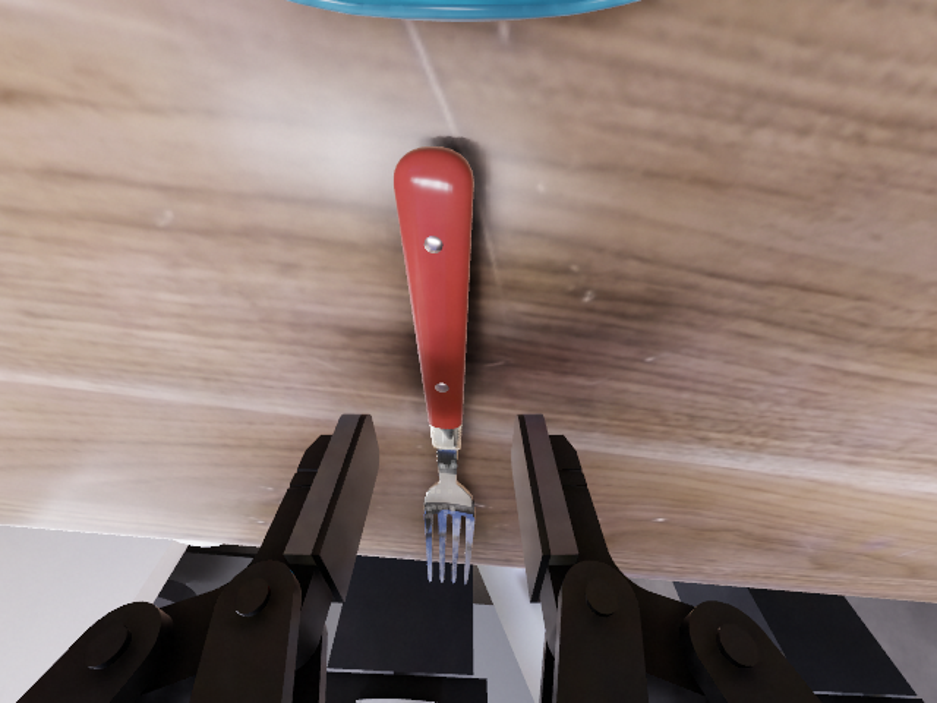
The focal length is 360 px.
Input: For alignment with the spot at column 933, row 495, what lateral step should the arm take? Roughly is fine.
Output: The left/right displacement of the spot at column 933, row 495 relative to the tool tip is 22 cm to the right.
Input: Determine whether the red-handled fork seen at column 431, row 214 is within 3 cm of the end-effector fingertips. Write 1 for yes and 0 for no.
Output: 0
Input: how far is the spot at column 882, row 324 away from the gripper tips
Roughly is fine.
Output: The spot at column 882, row 324 sits 14 cm from the gripper's fingertips.
